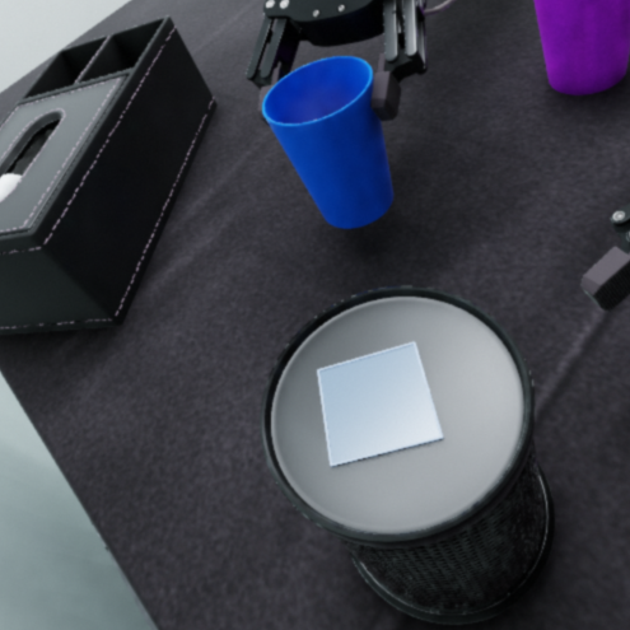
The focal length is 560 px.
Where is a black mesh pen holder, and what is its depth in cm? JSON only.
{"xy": [418, 393], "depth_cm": 17.3}
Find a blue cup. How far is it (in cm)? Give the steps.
Pixel: (329, 96)
Opposite edges: (312, 62), (341, 227)
Apparent span = sqrt((341 - 312)^2 + (227 - 62)^2) = 168 px
Actual span ≈ 9.4 cm
Distance = focal length * actual span / apparent span = 560 * 9.4 / 168 = 31.3 cm
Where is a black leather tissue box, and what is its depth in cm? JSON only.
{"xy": [113, 210], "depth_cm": 39.7}
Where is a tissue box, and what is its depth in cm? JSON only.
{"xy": [23, 204], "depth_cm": 35.7}
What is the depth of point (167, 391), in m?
0.340
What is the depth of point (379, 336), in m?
0.193
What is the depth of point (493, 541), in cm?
17.0
